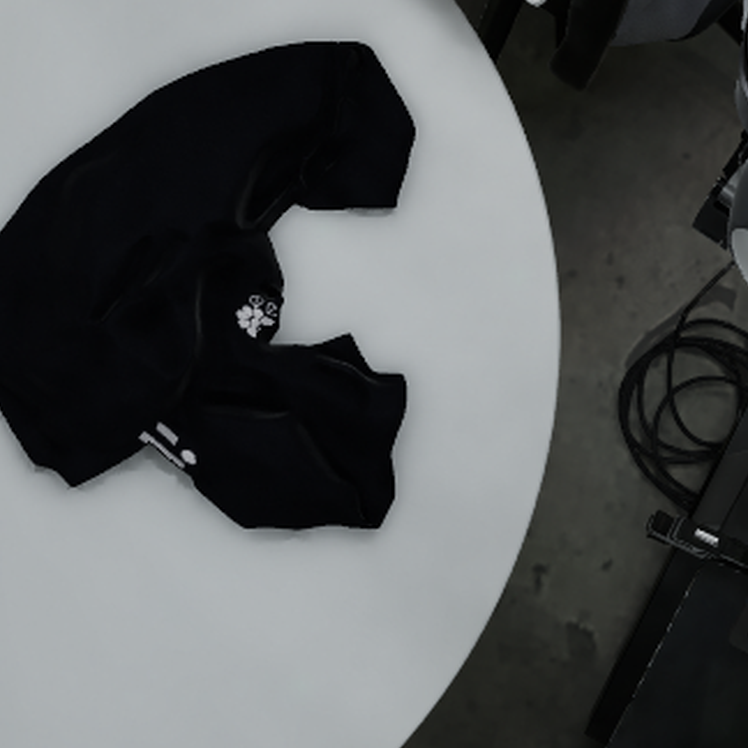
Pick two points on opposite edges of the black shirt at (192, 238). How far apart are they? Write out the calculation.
True size ≈ 30.1 cm
Opposite edges: (185, 473), (198, 69)
Size in the image = √((198 − 185)² + (473 − 69)²) = 404 px
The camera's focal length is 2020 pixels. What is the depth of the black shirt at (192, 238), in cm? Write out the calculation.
Distance from the camera = focal length × true size ÷ size in the image = 2020 × 30.1 ÷ 404 = 150.5 cm
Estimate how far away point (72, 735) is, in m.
1.46
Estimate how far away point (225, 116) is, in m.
1.50
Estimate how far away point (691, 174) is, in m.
2.29
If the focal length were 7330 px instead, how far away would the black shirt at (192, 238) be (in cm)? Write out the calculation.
Distance from the camera = focal length × true size ÷ size in the image = 7330 × 30.1 ÷ 404 = 546.1 cm
